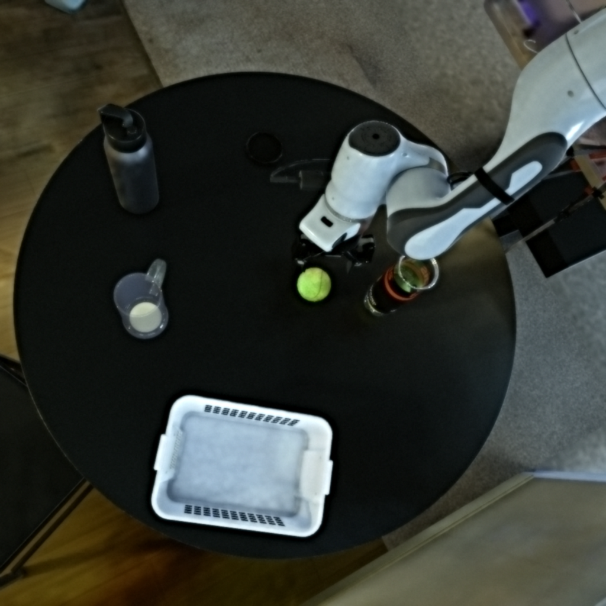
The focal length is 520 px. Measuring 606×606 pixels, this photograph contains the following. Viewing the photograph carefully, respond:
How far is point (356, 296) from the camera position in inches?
43.83

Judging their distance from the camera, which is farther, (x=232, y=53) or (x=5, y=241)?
(x=232, y=53)

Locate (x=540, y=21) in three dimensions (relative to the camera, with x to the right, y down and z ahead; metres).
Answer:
(0.520, -0.615, 1.128)

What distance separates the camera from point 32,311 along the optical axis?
3.181 feet

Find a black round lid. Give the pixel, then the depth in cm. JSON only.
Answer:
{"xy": [261, 142], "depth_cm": 116.8}

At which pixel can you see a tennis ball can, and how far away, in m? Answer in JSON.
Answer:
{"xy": [390, 283], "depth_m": 0.952}

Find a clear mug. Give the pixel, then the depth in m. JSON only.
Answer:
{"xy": [147, 295], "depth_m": 0.984}

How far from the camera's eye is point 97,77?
1971 mm

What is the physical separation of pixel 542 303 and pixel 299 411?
1.467 metres

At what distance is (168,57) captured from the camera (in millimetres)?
2053

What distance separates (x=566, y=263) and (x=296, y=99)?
4.028 feet

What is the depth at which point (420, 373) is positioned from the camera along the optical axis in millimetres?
1094

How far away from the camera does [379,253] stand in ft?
3.784

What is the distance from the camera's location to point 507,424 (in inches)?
75.41

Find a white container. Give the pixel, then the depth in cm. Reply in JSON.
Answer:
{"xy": [244, 449], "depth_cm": 97.8}

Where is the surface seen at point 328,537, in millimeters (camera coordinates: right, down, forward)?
(48, 439, 966)

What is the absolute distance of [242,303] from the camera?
41.61 inches

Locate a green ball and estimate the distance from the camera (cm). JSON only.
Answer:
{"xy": [313, 277], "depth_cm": 103.3}

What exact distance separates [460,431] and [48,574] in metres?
1.259

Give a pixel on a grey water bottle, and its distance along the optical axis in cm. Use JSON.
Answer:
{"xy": [139, 176], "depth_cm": 92.1}

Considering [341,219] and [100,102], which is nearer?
[341,219]

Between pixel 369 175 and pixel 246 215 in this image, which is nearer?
pixel 369 175

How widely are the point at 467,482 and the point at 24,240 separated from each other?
158.3 centimetres
